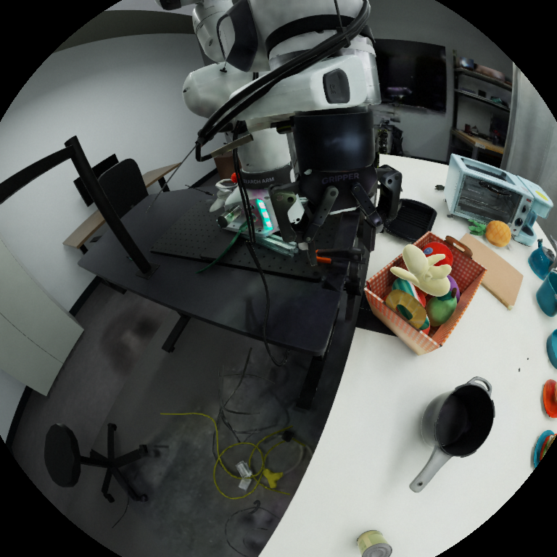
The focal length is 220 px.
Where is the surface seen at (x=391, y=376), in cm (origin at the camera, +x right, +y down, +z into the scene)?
(21.1, 18.3, 34.8)

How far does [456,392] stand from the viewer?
25.4cm

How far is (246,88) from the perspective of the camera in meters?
0.085

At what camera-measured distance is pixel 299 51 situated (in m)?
0.090

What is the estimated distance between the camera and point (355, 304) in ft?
4.423

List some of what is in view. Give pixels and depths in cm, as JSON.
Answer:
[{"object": "black saucepan", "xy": [470, 410], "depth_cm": 23.4}, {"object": "banana plush toy", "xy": [420, 269], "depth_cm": 35.0}, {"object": "green pear plush", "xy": [442, 312], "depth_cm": 33.9}, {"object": "orange plush", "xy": [492, 232], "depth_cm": 47.1}, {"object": "light blue toaster oven", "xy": [482, 194], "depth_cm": 46.0}]

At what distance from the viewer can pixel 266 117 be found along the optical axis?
19.5 cm

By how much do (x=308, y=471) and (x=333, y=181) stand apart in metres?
0.416

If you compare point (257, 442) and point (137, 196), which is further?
point (137, 196)

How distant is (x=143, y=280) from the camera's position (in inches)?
21.60

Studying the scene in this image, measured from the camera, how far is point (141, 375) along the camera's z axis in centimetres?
123.8

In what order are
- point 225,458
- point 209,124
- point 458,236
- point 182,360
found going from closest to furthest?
point 209,124 → point 458,236 → point 225,458 → point 182,360

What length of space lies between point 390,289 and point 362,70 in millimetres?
416

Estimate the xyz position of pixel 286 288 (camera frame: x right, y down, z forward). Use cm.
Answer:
(1.5, 1.9, 43.5)

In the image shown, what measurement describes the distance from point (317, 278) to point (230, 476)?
3.610 feet

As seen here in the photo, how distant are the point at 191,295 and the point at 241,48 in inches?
18.10

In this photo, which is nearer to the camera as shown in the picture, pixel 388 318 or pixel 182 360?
pixel 388 318

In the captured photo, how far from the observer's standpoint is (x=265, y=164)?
400 millimetres
